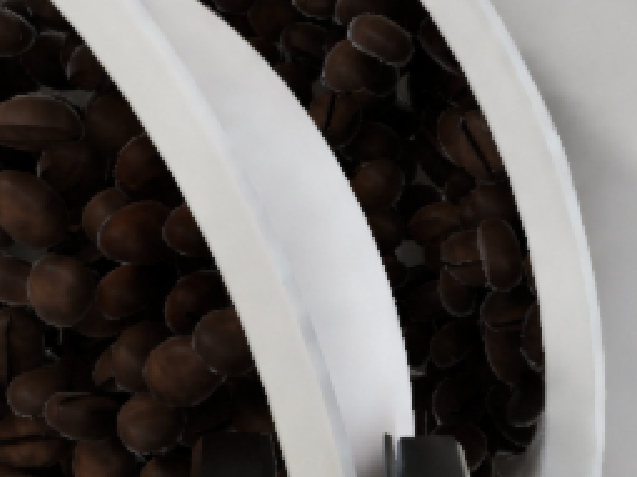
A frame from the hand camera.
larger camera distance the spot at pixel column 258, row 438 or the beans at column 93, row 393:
the beans at column 93, row 393
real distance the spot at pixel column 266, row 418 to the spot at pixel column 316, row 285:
4 cm
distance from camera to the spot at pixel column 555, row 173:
19 cm
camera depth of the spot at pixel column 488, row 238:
23 cm
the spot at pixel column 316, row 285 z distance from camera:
16 cm
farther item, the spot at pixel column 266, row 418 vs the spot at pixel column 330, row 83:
the spot at pixel column 330, row 83
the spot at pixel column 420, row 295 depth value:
25 cm
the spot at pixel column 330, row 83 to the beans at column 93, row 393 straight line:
6 cm
